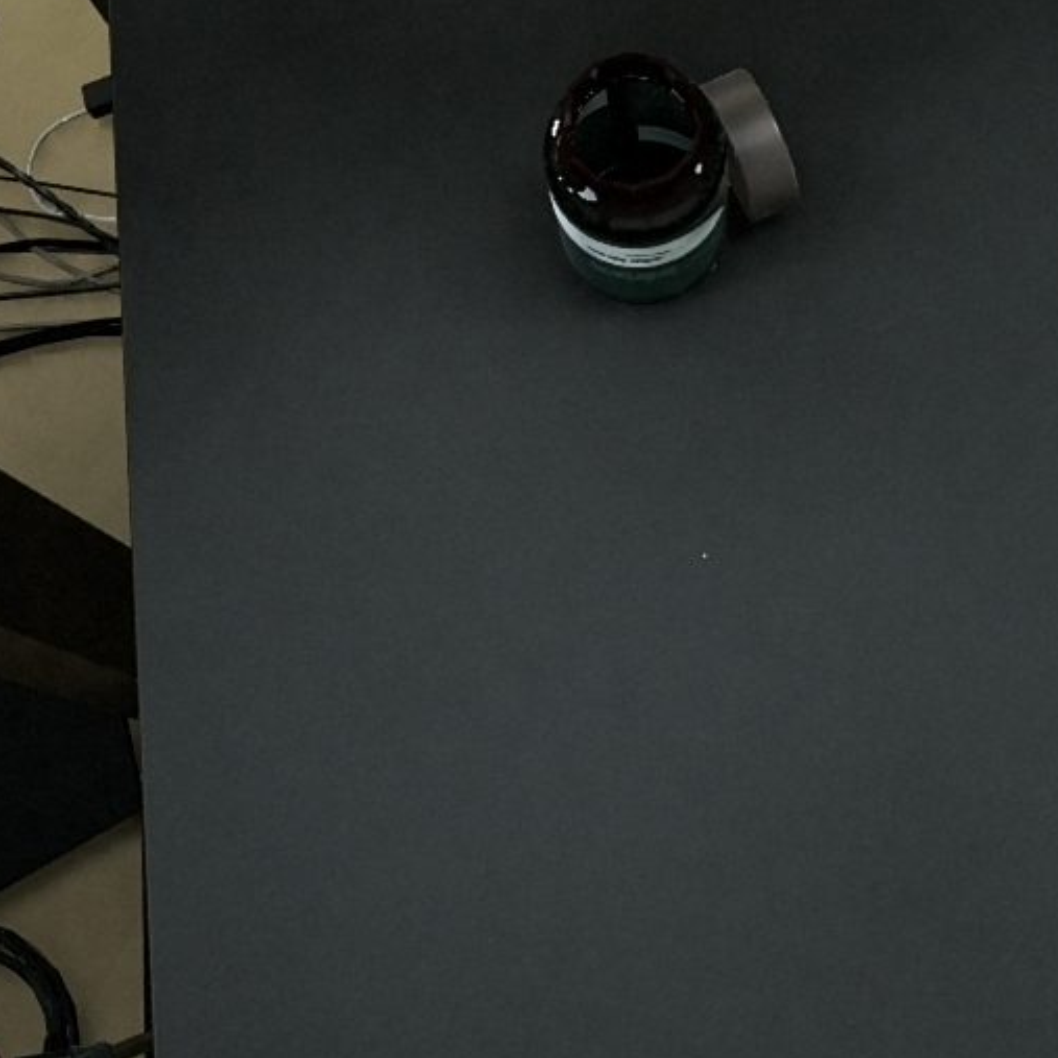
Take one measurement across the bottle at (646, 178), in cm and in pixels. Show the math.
Physical size ≈ 6.2 cm
Edges: (546, 178), (728, 178)
Size in pixels = 728 - 546 = 182 px
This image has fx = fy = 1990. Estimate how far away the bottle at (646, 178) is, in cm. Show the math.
Depth = focal length × physical size / size in pixels = 1990 × 6.2 / 182 = 67.8 cm
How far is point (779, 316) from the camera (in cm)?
76.0
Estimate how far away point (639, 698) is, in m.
0.73
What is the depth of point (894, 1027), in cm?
70.6
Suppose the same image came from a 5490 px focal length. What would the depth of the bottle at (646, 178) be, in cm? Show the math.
Depth = focal length × physical size / size in pixels = 5490 × 6.2 / 182 = 187.0 cm
